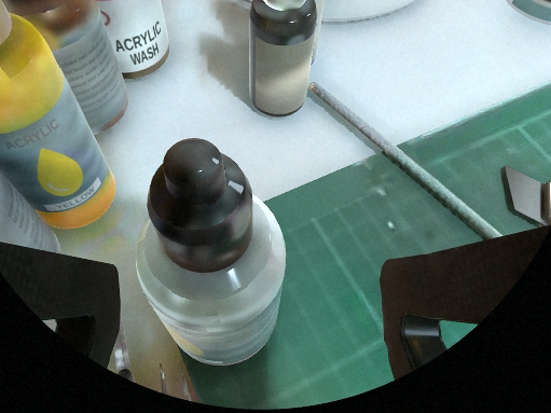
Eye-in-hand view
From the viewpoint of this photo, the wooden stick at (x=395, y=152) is 7.0 inches away.
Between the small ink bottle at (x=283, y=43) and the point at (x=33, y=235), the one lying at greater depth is the small ink bottle at (x=283, y=43).
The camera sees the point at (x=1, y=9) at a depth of 4.0 inches.
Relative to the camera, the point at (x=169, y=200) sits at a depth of 3.0 inches.
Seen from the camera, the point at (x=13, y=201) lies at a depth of 4.9 inches.
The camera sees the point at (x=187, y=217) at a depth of 3.0 inches.
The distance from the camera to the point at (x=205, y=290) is 3.6 inches.
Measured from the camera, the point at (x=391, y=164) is 7.1 inches away.
